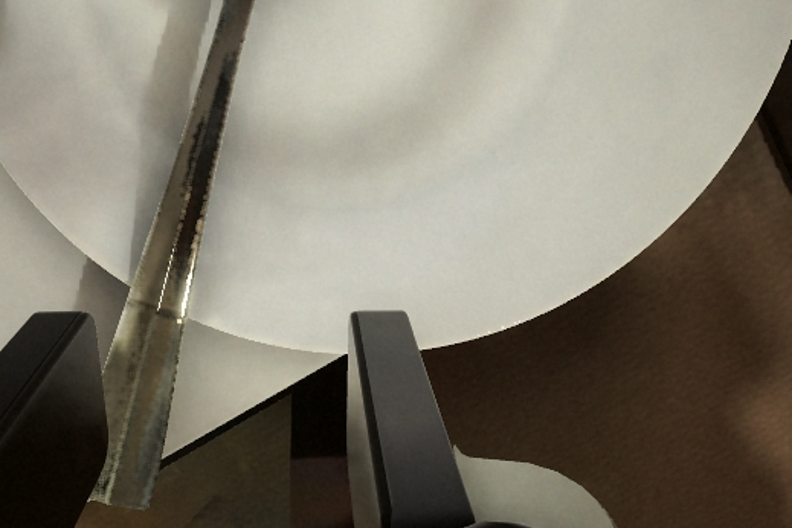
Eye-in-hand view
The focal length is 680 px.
Lining up the fingers on the point at <771, 14> means moving them 10.3 centimetres to the right and 4.5 centimetres up.
For a straight-on approach to the point at <11, 58>, shift the end effector 4.9 centimetres to the left and 3.6 centimetres up.
